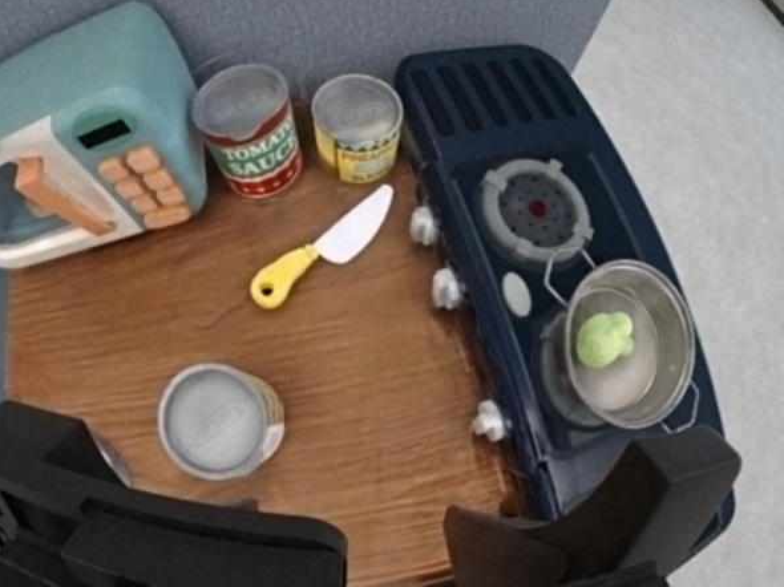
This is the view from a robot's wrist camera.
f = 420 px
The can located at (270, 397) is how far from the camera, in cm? ~23.9 centimeters.
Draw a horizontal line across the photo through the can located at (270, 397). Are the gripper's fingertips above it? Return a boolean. False.
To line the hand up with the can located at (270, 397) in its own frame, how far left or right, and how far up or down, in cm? 5.2 centimeters to the left / 1.2 centimeters down.
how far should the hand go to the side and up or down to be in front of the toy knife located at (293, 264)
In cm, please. 4.5 centimeters to the left / 5.2 centimeters up.
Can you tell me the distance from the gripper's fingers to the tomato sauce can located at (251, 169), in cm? ~22.5 centimeters.
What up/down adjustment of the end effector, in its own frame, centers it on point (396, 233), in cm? 6.8 centimeters up.
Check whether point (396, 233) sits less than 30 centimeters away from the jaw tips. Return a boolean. True
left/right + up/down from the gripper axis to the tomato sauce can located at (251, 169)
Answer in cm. 7.4 centimeters to the left / 11.8 centimeters up.
